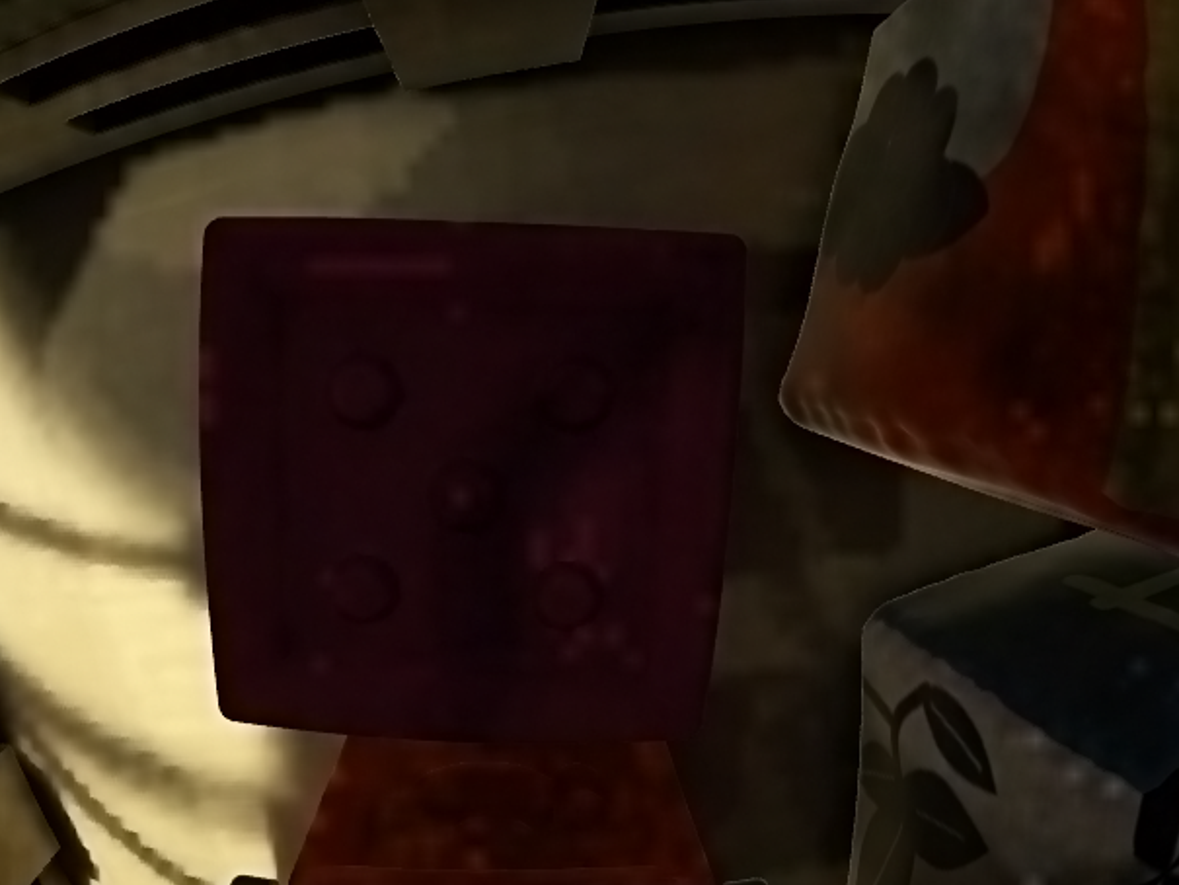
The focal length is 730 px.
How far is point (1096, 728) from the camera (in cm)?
6.2
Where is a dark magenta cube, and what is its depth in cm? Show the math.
Location: (558, 505)
Endpoints: (200, 471), (732, 492)
Apparent size = sqrt((732 - 200)^2 + (492 - 471)^2) = 532 px
True size ≈ 5.3 cm
Distance from the camera = focal length * true size / apparent size = 730 * 5.3 / 532 = 7.3 cm
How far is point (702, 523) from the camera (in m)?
0.070
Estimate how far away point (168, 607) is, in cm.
12.5
